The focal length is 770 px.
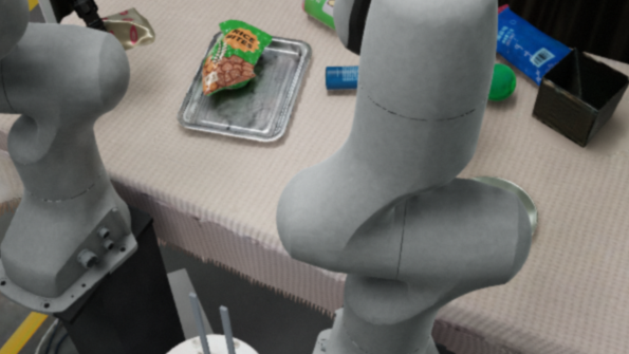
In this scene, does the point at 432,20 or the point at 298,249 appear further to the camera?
the point at 298,249

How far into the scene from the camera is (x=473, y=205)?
72.8 cm

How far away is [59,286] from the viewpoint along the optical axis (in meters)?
1.08

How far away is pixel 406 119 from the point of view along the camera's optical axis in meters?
0.60

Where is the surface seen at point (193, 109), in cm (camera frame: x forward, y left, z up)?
(134.2, 21.1, 11.9)

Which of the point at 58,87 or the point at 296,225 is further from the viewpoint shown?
the point at 58,87

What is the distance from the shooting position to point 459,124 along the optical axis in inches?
24.08

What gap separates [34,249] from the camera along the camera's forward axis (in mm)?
1062

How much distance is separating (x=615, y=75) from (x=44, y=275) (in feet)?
3.14

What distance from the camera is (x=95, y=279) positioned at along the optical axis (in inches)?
43.91

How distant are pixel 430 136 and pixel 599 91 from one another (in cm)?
82.2

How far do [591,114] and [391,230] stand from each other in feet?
2.12

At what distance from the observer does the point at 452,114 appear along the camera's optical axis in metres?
0.60

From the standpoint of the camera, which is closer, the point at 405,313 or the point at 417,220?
the point at 417,220

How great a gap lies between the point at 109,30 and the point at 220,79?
200 millimetres

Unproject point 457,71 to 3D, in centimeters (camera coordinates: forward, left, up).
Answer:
(57.2, -10.7, 7.9)

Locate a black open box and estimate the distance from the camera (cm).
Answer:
[578,75], 133.8 cm

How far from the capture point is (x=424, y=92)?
1.911 feet
